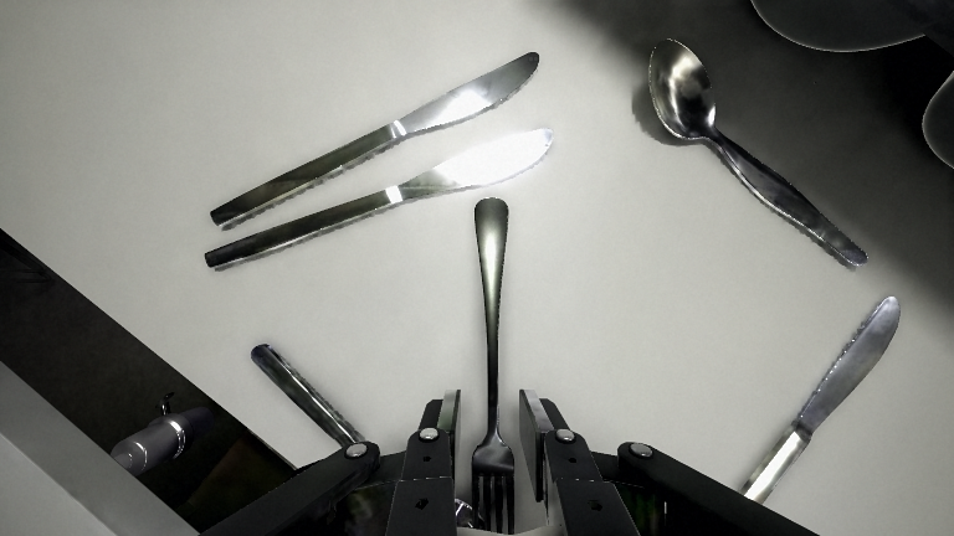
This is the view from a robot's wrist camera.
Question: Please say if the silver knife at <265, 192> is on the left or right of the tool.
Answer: Left.

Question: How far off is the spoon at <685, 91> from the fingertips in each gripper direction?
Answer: I'd say 11.5 centimetres right, 16.7 centimetres up and 3.7 centimetres forward.

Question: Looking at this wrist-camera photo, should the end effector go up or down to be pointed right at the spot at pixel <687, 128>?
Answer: Up, as the camera sees it.

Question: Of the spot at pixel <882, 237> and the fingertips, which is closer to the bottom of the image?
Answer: The fingertips are nearer the bottom of the image than the spot at pixel <882, 237>.

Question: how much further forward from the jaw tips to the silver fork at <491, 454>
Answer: 3.7 centimetres forward.

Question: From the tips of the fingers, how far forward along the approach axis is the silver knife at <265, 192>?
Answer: Roughly 3.8 centimetres ahead of the tips.

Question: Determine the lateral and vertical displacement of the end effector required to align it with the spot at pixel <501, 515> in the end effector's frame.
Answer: The in-plane displacement from the gripper axis to the spot at pixel <501, 515> amounts to 0.7 centimetres right and 7.4 centimetres down.

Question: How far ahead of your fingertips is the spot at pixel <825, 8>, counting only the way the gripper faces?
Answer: Around 1.4 centimetres to go.

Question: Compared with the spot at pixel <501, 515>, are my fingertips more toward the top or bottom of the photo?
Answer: The fingertips are nearer the top of the photo than the spot at pixel <501, 515>.

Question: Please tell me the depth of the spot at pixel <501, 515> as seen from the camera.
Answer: About 16.2 centimetres from the camera.

